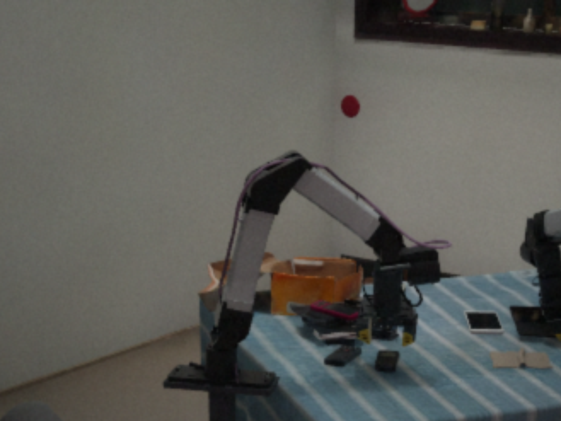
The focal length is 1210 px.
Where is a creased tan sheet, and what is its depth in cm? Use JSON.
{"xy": [497, 357], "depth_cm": 252.1}
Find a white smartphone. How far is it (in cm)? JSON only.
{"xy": [495, 326], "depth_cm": 270.3}
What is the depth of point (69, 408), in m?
3.44
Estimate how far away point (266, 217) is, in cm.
222.1
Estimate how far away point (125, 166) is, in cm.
379.0
